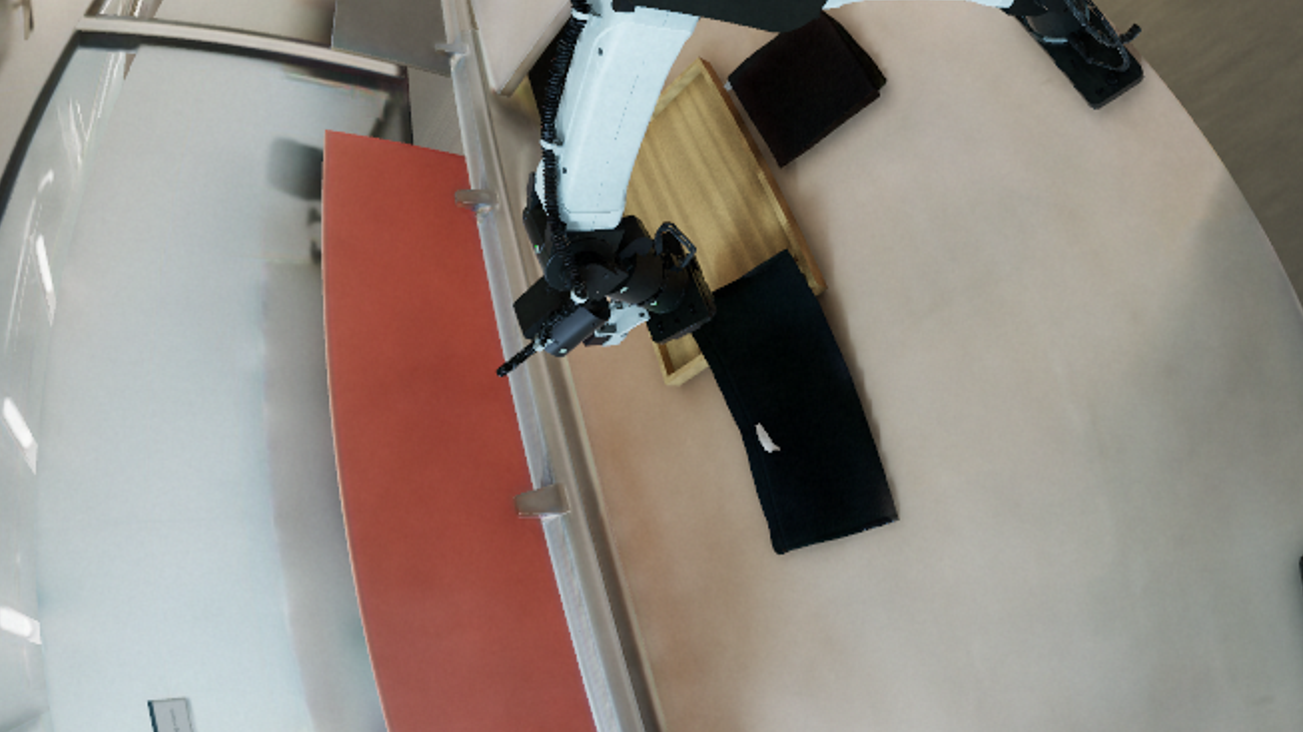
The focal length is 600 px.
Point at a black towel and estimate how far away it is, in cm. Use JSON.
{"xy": [799, 451], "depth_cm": 64.3}
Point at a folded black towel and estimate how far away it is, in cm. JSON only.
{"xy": [815, 78], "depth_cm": 59.3}
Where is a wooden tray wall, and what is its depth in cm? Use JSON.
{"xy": [777, 198], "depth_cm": 64.5}
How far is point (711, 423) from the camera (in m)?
0.756
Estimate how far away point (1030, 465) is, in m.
0.461
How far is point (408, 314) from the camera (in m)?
0.914
